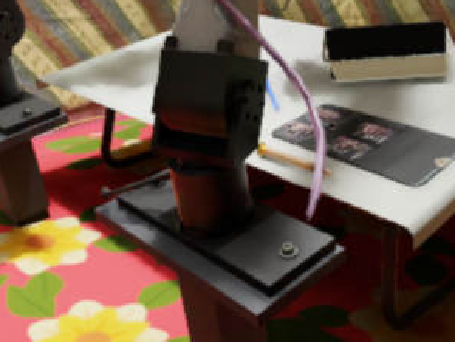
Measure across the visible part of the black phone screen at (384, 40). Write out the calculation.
True size: about 15.1 cm
Edge pixels: (326, 44), (445, 36)
Apparent size = sqrt((445 - 326)^2 + (44 - 36)^2) = 119 px
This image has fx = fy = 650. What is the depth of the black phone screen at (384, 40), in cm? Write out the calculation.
Distance from the camera = focal length * true size / apparent size = 650 * 15.1 / 119 = 82.5 cm
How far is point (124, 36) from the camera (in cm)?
135.3
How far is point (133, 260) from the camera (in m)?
0.846
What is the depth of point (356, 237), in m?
0.912
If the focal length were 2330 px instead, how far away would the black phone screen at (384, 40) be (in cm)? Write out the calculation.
Distance from the camera = focal length * true size / apparent size = 2330 * 15.1 / 119 = 295.7 cm
